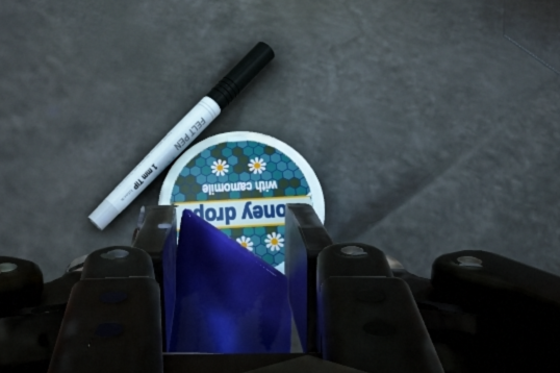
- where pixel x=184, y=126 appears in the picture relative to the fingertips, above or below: above
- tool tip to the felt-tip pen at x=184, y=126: 17 centimetres
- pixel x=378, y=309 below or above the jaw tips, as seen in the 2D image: below
